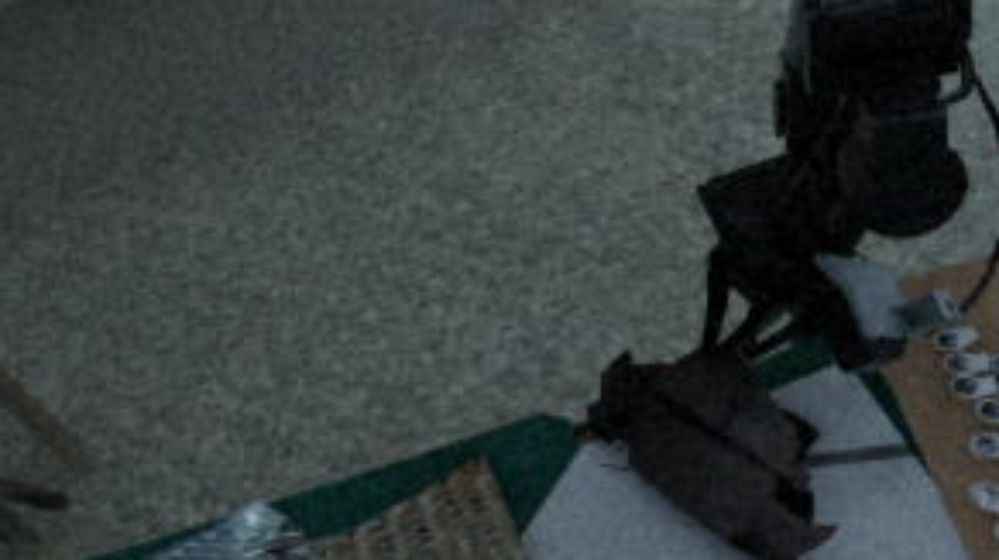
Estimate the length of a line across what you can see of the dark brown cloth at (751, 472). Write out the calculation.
Actual span ≈ 21.8 cm
Opposite edges: (624, 354), (826, 542)
Span in pixels = √((826 − 624)² + (542 − 354)²) = 276 px
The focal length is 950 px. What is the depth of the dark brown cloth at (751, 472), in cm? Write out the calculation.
Distance from the camera = focal length × actual span ÷ span in pixels = 950 × 21.8 ÷ 276 = 75.0 cm
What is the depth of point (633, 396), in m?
0.781
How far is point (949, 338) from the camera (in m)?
0.748
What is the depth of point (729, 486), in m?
0.691
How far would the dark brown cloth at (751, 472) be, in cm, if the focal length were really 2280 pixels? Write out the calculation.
Distance from the camera = focal length × actual span ÷ span in pixels = 2280 × 21.8 ÷ 276 = 180.1 cm
